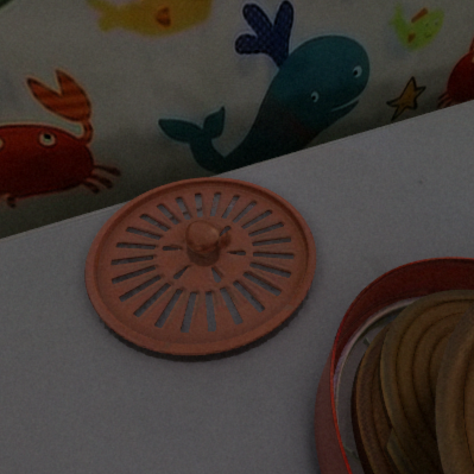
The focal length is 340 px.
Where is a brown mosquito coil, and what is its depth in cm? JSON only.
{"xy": [375, 433], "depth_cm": 14.2}
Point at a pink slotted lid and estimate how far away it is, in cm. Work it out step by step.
Position in the image: (190, 244)
Edges: (85, 266), (315, 266)
Span in the image = 315 - 85 = 230 px
Physical span ≈ 15.7 cm
Distance = focal length * physical span / span in the image = 340 * 15.7 / 230 = 23.2 cm
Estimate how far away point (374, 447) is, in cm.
13.8
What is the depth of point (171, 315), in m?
0.214
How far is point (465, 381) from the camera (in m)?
0.102
